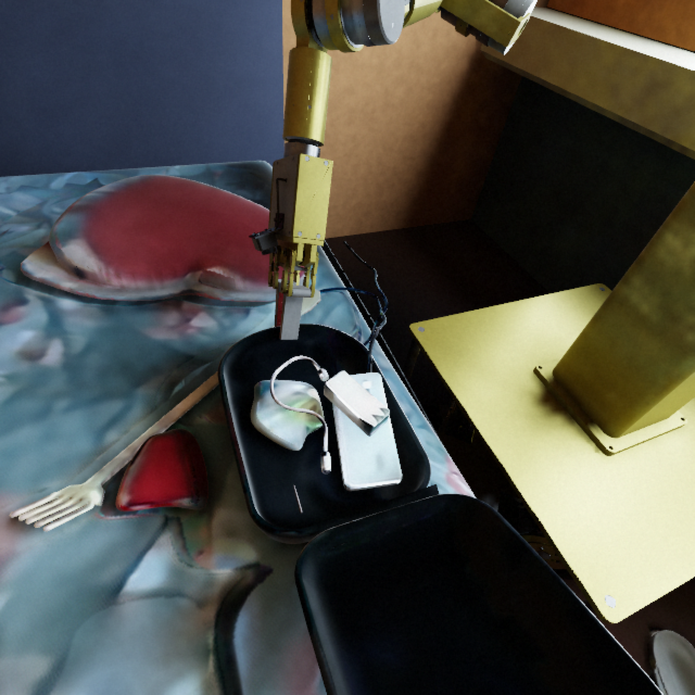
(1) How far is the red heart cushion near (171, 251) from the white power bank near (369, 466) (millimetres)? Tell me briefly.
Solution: Straight line: 407 mm.
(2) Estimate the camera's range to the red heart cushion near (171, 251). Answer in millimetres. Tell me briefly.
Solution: Looks like 575 mm.
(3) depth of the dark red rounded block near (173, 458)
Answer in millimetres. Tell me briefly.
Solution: Roughly 423 mm from the viewpoint.
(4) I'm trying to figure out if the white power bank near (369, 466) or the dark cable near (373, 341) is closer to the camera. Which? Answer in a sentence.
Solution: That would be the white power bank.
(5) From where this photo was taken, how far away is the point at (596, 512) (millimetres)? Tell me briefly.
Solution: About 543 mm from the camera.
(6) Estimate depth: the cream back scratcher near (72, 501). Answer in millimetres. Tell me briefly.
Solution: Depth: 397 mm.
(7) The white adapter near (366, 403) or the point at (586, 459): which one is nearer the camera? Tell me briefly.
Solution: The white adapter near (366, 403), by the look of it.
